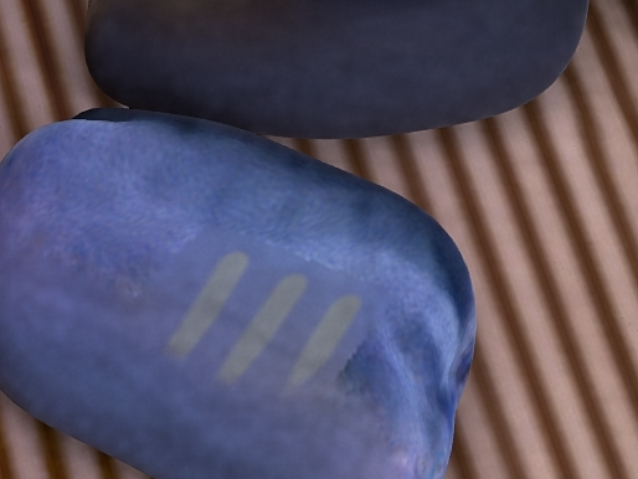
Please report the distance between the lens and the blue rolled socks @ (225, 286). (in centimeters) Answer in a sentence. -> The distance from the camera to the blue rolled socks @ (225, 286) comes out to 52.5 centimetres.
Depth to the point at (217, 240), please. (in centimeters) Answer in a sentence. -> Seen from the camera, the point at (217, 240) lies at a depth of 53.0 centimetres.
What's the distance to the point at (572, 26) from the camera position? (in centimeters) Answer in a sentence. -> The depth of the point at (572, 26) is 58.9 centimetres.
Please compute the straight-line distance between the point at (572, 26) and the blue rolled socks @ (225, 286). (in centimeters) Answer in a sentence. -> A string stretched from the point at (572, 26) to the blue rolled socks @ (225, 286) would measure 9.8 centimetres.
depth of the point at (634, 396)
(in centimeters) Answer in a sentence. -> The point at (634, 396) sits 56.5 centimetres from the camera.
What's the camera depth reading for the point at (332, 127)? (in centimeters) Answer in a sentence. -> The distance between the lens and the point at (332, 127) is 59.1 centimetres.
